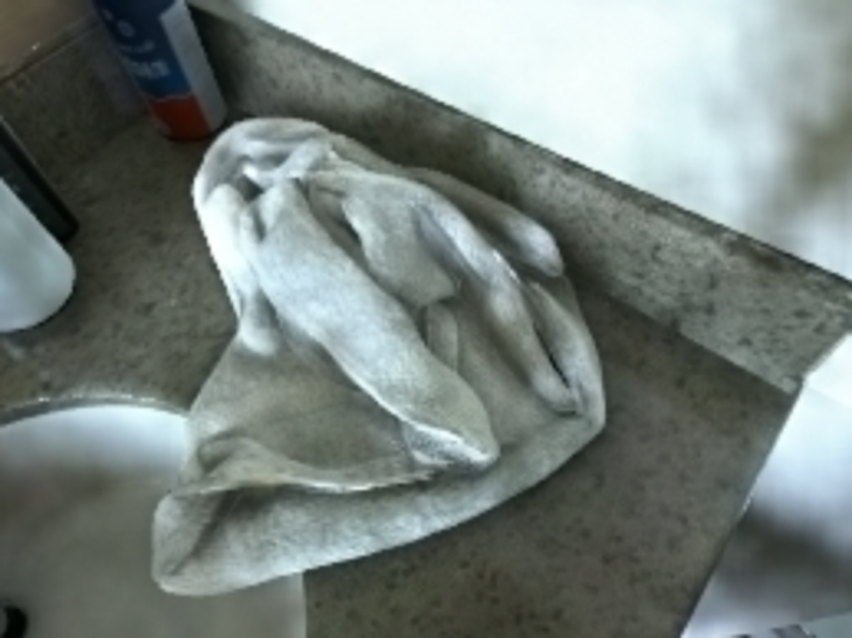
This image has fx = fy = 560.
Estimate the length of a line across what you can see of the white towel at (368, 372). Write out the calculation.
Physical size ≈ 23.6 cm
Endpoints: (224, 355), (604, 402)
Size in the image = √((604 - 224)² + (402 - 355)²) = 383 px
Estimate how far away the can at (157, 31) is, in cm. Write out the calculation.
Physical size ≈ 5.9 cm
Endpoints: (117, 52), (190, 15)
Size in the image = √((190 - 117)² + (52 - 15)²) = 82 px
Distance = focal length · physical size / size in the image = 560 · 5.9 / 82 = 40.3 cm
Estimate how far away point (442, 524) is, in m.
0.304
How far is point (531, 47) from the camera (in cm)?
30.3
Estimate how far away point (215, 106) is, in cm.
46.7
